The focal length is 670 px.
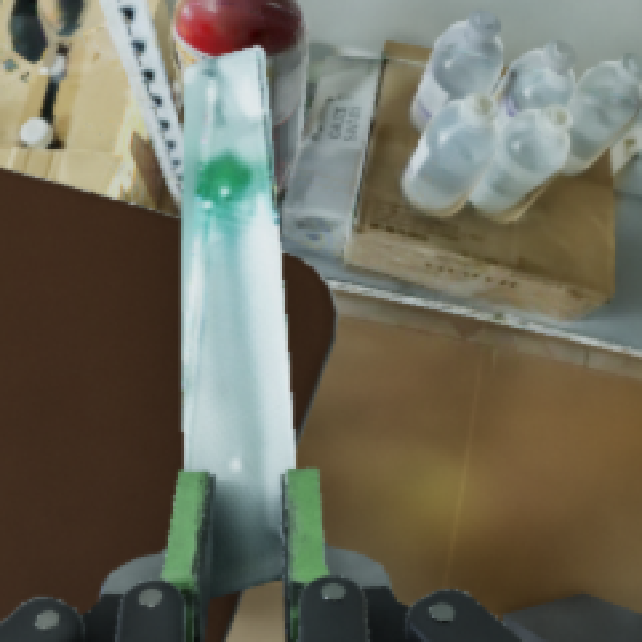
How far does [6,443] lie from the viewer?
0.217 metres

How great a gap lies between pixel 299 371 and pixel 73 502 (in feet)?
0.298

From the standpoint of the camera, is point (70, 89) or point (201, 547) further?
point (70, 89)

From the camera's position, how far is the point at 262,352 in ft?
0.518

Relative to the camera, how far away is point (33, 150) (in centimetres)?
70.0

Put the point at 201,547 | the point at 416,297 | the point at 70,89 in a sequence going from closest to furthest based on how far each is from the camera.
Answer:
1. the point at 201,547
2. the point at 70,89
3. the point at 416,297

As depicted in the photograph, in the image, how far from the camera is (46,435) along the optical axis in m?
0.219

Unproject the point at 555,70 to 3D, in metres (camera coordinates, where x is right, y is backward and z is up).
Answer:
(0.239, -0.632, 0.259)

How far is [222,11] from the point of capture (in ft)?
1.857

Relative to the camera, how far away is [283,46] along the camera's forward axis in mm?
616

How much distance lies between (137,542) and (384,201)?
0.628 meters

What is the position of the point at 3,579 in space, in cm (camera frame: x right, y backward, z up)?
(-11.2, -20.6, -8.9)

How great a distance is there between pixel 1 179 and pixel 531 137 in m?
0.529

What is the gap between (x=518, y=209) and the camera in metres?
0.743

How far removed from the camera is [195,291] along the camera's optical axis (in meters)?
0.160

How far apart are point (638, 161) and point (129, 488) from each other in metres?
0.901

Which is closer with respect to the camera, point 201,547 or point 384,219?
point 201,547
